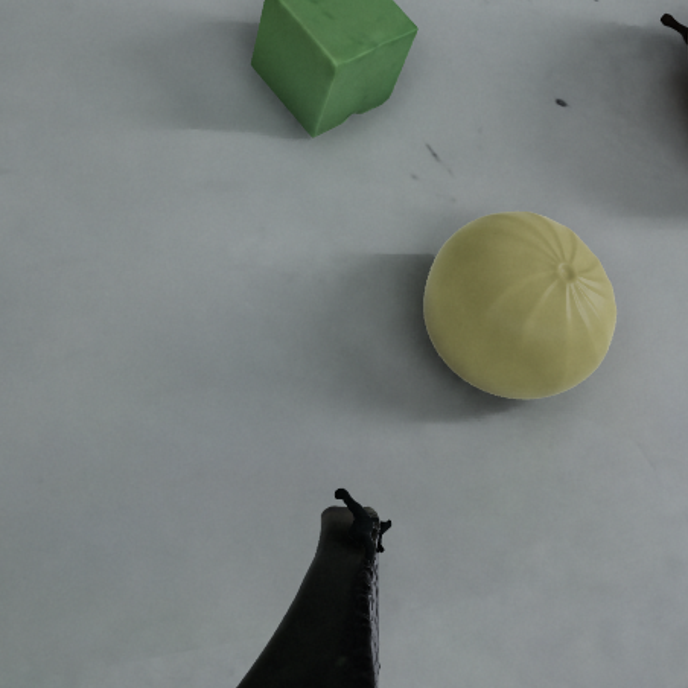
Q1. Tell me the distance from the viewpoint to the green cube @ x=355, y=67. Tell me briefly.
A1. Estimated at 264 millimeters.

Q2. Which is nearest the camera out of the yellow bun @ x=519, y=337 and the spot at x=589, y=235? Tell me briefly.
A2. That's the yellow bun @ x=519, y=337.

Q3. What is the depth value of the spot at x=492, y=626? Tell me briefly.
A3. Looks like 232 millimeters.

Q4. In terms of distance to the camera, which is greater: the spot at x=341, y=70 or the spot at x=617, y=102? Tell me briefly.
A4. Farther: the spot at x=617, y=102

